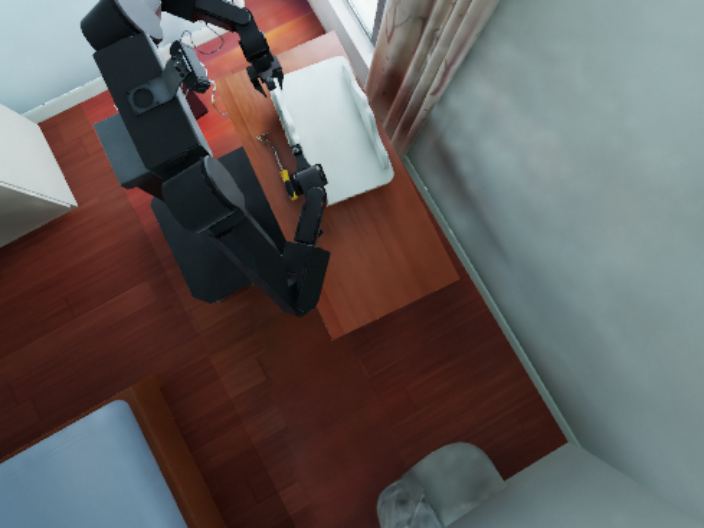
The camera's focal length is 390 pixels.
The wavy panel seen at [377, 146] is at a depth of 1.25 metres.
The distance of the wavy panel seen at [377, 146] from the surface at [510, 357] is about 1.39 metres.
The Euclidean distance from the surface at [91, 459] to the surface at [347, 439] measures 1.11 metres.
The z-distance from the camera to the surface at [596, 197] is 1.01 metres.
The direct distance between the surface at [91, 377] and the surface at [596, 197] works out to 2.26 metres.
